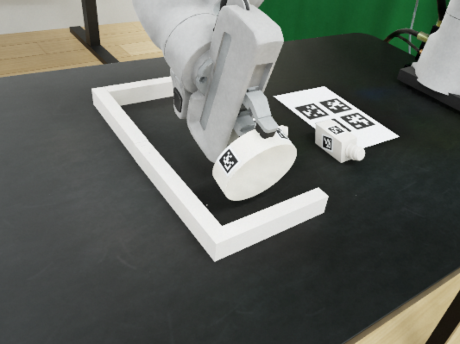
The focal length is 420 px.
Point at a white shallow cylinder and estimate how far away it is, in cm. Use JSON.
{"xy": [241, 159], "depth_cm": 45.1}
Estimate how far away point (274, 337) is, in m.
0.40
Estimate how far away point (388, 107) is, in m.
0.84
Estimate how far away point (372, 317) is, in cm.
43.6
